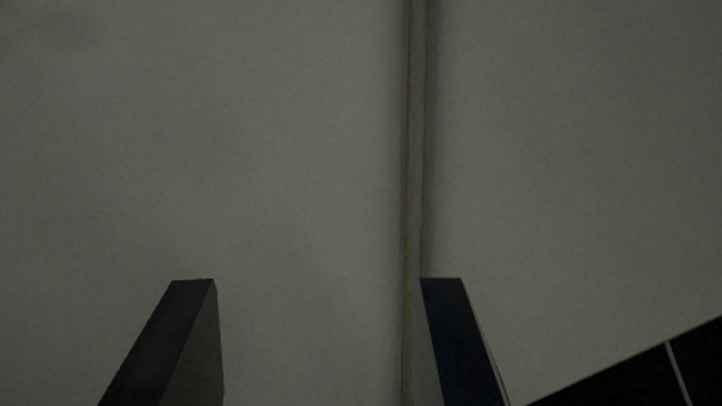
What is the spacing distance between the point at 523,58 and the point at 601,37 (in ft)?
0.062

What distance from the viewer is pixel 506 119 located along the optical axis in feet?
0.508

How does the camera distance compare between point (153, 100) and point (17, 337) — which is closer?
point (153, 100)

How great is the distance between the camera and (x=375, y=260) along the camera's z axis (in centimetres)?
16.9

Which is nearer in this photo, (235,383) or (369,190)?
(369,190)

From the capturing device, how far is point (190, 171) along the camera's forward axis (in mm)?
162

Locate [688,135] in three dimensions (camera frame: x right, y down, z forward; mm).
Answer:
(83, -17, 155)

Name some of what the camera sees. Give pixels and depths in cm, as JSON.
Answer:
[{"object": "thin stick", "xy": [417, 140], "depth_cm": 15.2}]

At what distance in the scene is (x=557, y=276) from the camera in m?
0.169

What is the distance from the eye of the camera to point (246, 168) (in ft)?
0.529

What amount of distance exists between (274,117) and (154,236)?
1.91 inches

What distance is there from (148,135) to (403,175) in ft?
0.222

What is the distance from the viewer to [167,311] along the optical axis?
0.243 feet

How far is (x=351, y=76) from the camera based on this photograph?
15.2cm

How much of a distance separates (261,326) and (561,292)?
0.086 metres

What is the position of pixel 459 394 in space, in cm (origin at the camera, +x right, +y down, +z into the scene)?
(1.0, 1.9, 6.0)

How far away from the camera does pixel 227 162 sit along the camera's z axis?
0.528 feet

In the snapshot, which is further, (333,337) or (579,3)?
(333,337)
